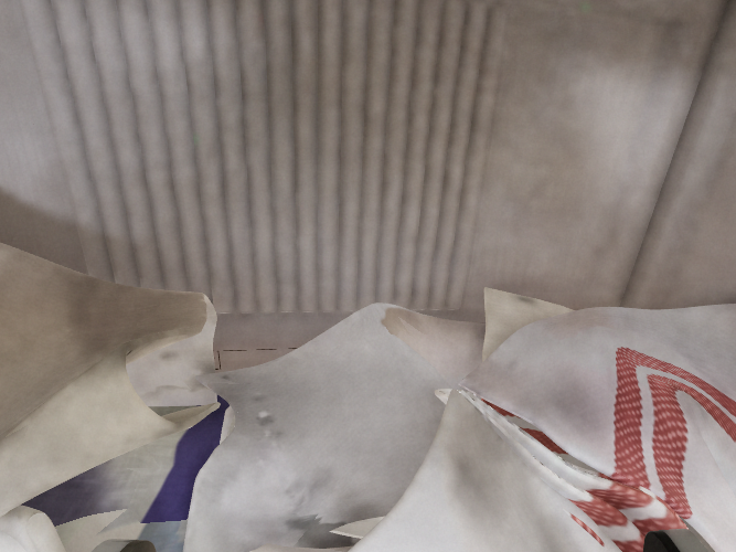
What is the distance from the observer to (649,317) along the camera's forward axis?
0.198m

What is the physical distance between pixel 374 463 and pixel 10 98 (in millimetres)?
218

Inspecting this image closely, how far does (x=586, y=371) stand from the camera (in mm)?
133

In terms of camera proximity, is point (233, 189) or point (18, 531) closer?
point (18, 531)

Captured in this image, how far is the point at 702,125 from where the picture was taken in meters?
0.210

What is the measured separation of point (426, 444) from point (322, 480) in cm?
3.9

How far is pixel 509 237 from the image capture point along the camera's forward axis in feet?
0.835

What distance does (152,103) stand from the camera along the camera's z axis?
0.691ft

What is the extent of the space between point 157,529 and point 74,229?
15.1 centimetres

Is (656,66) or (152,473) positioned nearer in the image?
(152,473)

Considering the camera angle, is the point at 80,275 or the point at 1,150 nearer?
the point at 80,275

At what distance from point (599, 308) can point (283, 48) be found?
0.653 feet

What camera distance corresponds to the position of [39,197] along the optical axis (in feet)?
0.749

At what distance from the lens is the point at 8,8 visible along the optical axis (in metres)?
0.195

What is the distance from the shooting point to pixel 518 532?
0.080m

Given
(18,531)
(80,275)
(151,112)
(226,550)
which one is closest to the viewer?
(18,531)

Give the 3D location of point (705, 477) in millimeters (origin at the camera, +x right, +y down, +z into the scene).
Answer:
(102, 61, 110)

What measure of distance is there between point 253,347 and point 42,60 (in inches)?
6.42

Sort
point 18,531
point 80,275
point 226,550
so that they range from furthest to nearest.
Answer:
point 80,275, point 226,550, point 18,531

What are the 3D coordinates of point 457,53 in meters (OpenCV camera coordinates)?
(0.047, -0.112, 0.207)

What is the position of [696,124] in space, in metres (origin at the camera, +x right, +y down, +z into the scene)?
(0.191, -0.088, 0.213)

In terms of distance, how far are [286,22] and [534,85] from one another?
0.128m

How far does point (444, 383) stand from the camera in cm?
17.4
